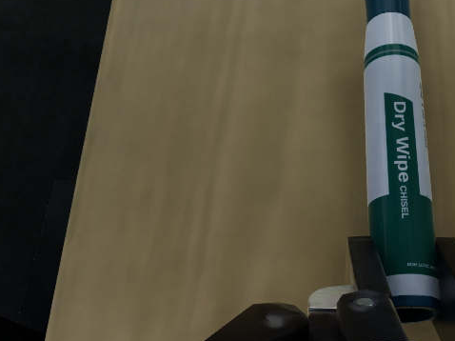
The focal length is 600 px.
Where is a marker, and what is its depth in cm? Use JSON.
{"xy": [397, 101], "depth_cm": 17.5}
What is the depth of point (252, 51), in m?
0.235
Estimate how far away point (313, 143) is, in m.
0.223
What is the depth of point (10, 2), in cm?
116.8
